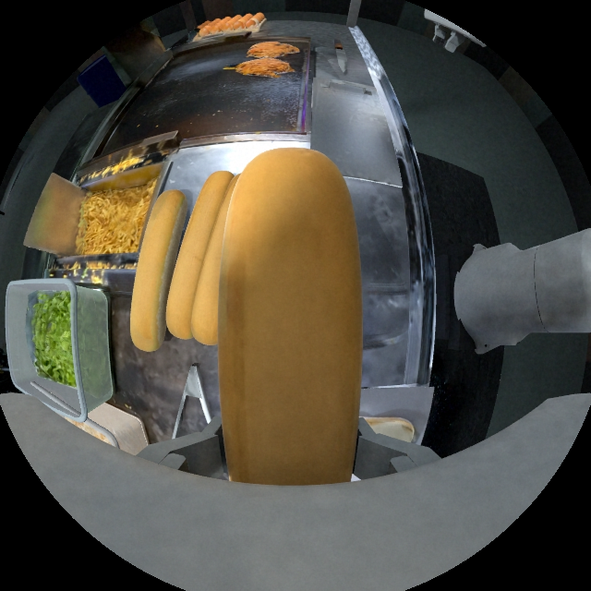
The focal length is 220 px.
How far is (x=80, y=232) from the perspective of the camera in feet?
0.965

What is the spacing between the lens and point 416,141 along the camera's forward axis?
120.4 cm

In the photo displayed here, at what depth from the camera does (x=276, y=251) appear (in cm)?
5.3

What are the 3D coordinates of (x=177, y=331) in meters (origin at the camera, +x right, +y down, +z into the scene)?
(-0.132, 0.041, 0.217)

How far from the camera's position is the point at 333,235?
0.055 meters

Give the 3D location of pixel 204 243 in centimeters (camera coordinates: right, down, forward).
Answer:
(-10.2, -5.9, 22.5)

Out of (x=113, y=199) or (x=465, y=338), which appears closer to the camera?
(x=465, y=338)

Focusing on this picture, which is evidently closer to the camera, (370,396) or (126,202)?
(370,396)

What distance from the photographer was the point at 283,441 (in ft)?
0.155

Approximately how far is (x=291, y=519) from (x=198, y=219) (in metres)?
0.265

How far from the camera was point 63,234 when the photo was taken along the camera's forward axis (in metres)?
0.250

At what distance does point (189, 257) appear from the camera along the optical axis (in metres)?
0.220

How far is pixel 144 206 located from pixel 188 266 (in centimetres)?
23.6

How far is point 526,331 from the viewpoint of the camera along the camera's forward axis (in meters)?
0.160

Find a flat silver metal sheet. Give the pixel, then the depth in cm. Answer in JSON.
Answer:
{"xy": [342, 119], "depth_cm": 29.0}

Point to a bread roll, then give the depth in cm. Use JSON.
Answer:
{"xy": [272, 208], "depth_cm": 5.5}

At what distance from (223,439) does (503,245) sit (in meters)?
0.382

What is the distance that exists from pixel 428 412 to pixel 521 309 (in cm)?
18.3

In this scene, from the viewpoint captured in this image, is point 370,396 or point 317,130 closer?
point 370,396
